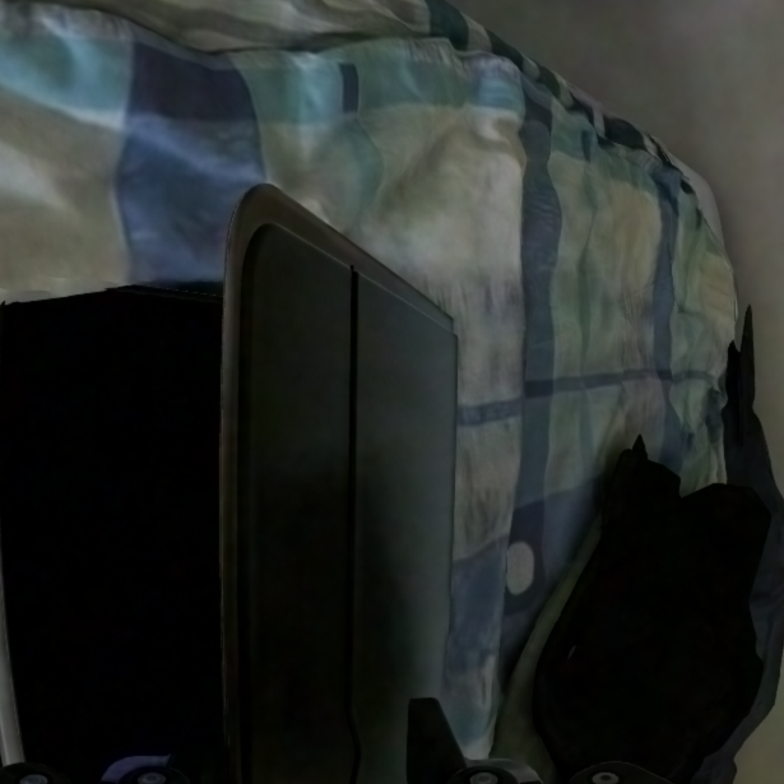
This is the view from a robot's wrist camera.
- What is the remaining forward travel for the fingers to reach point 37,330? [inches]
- About 1.6 in along the axis.
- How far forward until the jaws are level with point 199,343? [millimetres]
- Something like 84 mm.
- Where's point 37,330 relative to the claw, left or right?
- Confirmed: left.
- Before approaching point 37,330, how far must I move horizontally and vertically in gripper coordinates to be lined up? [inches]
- You'd move 3.3 in to the left and 3.9 in up.
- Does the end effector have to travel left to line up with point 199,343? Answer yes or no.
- Yes
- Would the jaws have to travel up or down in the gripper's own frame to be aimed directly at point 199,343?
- Move up.
